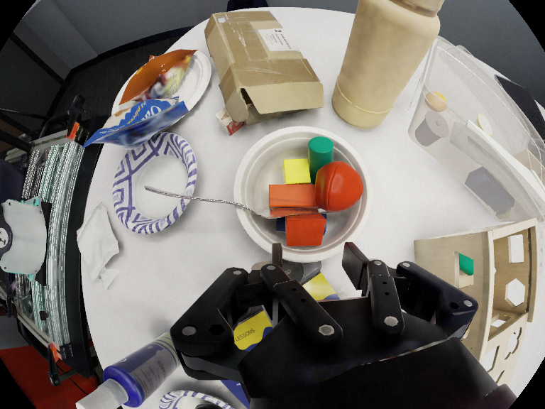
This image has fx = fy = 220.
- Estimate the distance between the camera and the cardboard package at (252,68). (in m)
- 0.253 m
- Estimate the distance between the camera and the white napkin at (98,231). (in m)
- 0.285 m
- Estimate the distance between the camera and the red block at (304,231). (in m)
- 0.215 m
